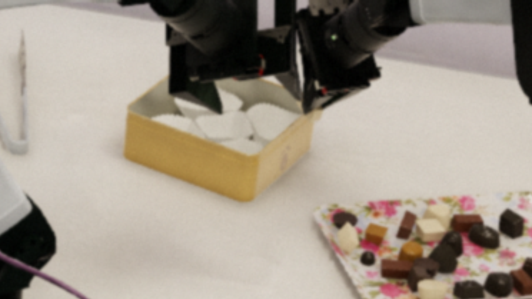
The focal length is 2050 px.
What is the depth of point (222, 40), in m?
2.017
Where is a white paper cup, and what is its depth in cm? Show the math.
Pixel: (229, 120)
Edge pixels: (201, 130), (250, 123)
Apparent size = √((250 − 201)² + (130 − 123)²) = 49 px
True size ≈ 6.0 cm
Depth = focal length × true size / apparent size = 2050 × 6.0 / 49 = 251.0 cm
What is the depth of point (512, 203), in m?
2.403
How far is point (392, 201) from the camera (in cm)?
236.1
